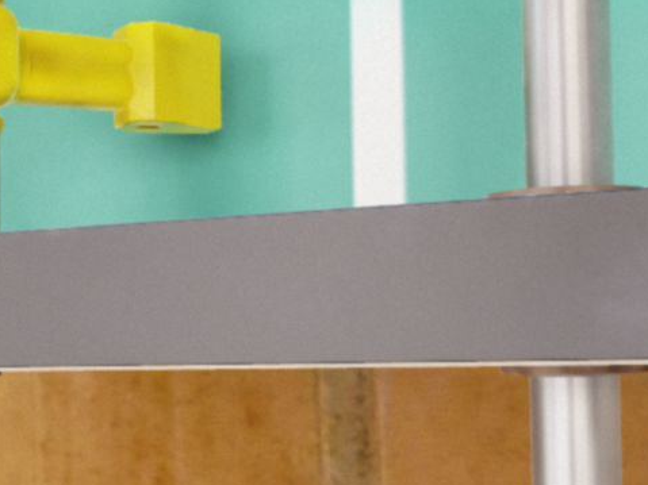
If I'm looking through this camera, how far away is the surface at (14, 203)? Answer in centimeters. ~38.8 cm
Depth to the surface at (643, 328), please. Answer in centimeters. ~18.6 cm
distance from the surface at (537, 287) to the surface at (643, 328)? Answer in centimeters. ~1.7 cm
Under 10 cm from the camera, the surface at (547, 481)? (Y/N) N
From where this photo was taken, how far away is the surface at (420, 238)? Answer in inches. ~8.0 in
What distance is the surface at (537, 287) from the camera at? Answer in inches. ~7.6 in
